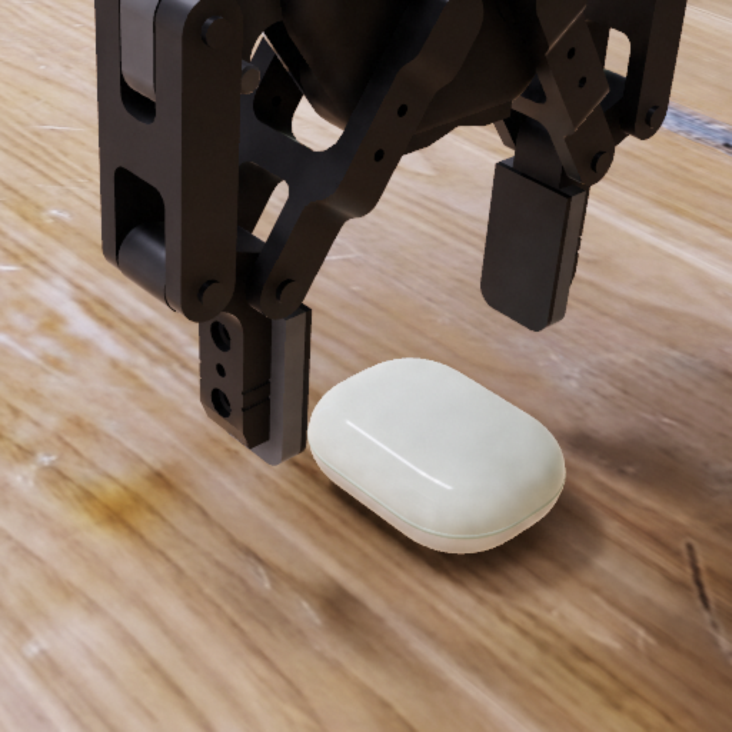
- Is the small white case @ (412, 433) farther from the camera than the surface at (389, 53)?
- yes
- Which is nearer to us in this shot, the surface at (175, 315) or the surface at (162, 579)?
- the surface at (162, 579)
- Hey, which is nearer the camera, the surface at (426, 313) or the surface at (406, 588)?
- the surface at (406, 588)
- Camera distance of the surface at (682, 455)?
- 34.9 centimetres
